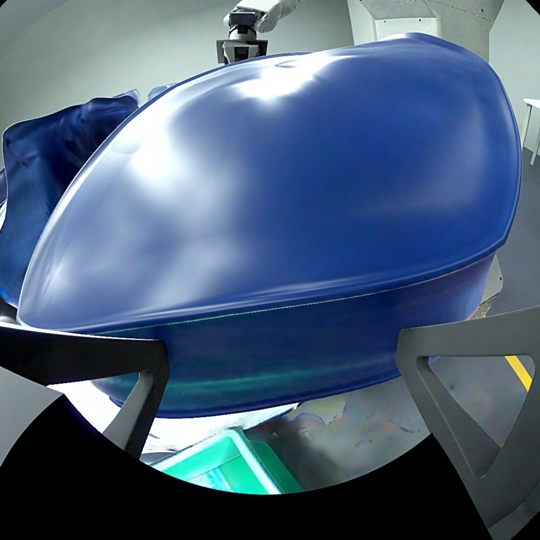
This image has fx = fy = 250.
The camera is separated from pixel column 28, row 160 by 0.153 m.
The actual distance between pixel column 126, row 103 and pixel column 306, row 339 is close to 0.475 m.
In this image, the depth of pixel column 85, row 243 is roughly 0.102 m.
Between pixel column 442, row 467 and pixel column 405, row 201, the one that lies farther from the camera is pixel column 405, row 201.
As for pixel column 105, row 311 and pixel column 126, row 103, the farther away is pixel column 126, row 103.
The picture puts pixel column 306, row 339 at a depth of 0.090 m.
Going straight from pixel column 105, row 311 to pixel column 28, row 160 covers 0.229 m.
